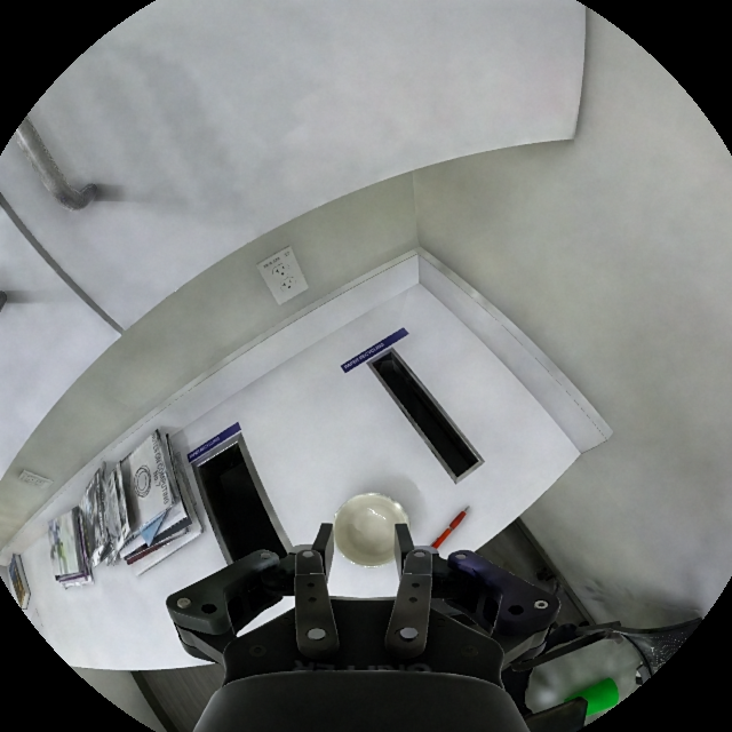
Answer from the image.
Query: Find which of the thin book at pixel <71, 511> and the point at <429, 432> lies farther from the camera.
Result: It would be the point at <429, 432>.
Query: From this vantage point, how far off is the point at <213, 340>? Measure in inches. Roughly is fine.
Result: It's 22 inches away.
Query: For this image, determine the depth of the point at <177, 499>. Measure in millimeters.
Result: The depth is 491 millimeters.
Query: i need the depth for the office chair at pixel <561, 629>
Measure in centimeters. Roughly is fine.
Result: I'd say 49 centimeters.
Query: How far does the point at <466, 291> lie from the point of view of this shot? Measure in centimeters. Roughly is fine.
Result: Looks like 58 centimeters.
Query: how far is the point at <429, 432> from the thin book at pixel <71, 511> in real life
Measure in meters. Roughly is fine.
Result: Estimated: 1.42 meters.
